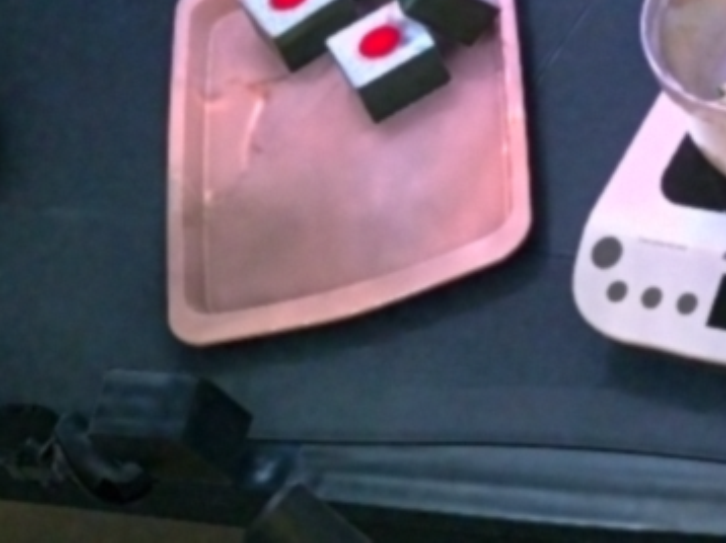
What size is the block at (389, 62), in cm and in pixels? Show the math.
Physical size ≈ 4.2 cm
Opposite edges: (364, 18), (413, 103)
Apparent size = √((413 - 364)² + (103 - 18)²) = 98 px
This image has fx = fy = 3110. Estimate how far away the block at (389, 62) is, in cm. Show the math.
Distance = focal length · physical size / apparent size = 3110 · 4.2 / 98 = 133.3 cm
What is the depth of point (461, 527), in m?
1.121
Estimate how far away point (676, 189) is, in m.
1.145
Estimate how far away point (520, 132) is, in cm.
122.3
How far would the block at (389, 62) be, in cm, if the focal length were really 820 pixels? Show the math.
Distance = focal length · physical size / apparent size = 820 · 4.2 / 98 = 35.1 cm
